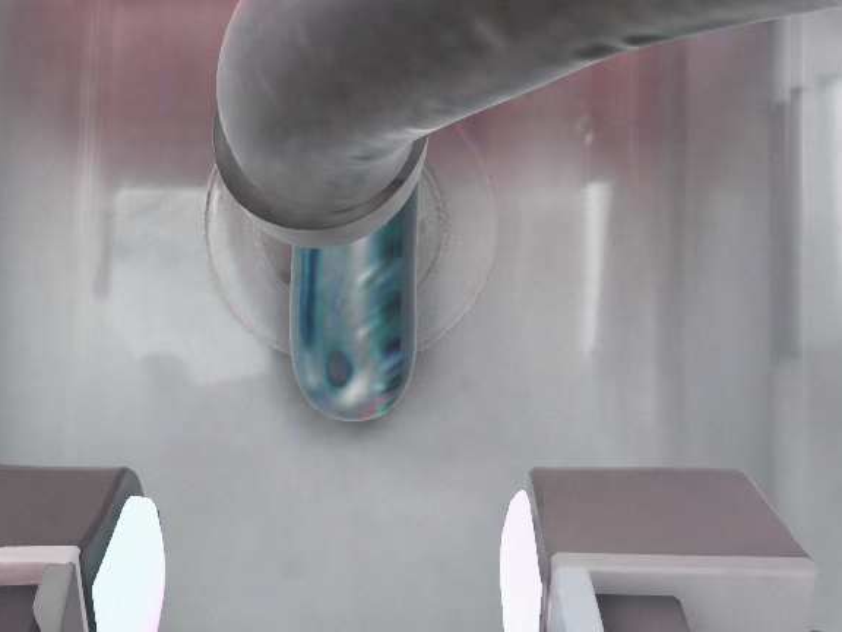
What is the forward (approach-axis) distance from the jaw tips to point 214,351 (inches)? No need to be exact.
roughly 4in
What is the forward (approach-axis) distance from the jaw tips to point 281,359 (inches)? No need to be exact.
roughly 4in
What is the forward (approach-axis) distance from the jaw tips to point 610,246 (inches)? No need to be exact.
roughly 5in
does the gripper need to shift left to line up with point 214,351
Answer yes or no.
yes
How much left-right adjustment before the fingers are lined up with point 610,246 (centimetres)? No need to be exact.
right by 5cm
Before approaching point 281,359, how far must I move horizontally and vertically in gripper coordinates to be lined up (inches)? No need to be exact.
left by 1in / down by 1in
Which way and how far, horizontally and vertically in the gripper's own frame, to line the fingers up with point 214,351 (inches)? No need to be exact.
left by 1in / down by 1in
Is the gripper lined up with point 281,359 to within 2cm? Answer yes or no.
no
